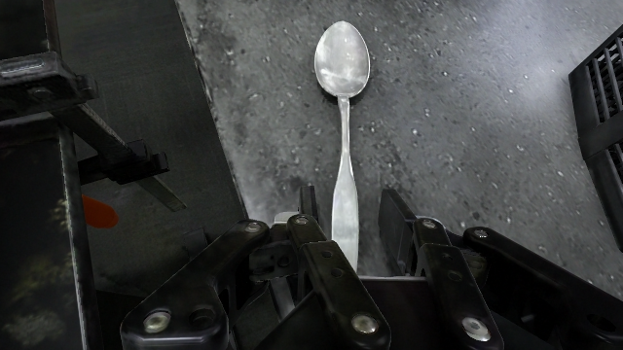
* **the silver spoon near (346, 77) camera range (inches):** 8.7
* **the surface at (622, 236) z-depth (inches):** 7.2
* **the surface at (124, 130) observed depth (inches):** 49.9
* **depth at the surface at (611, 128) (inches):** 7.5
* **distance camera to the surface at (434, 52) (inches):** 9.5
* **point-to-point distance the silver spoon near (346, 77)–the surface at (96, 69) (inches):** 61.7
